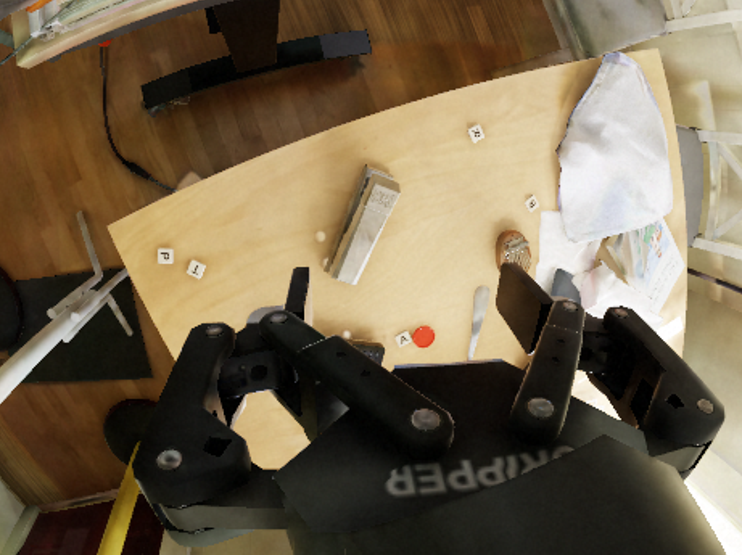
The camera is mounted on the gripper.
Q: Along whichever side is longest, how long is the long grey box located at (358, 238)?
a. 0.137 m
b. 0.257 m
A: a
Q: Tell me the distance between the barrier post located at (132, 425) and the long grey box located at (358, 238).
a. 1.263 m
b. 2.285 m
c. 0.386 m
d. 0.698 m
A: a
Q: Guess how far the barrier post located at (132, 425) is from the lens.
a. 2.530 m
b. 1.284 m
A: b
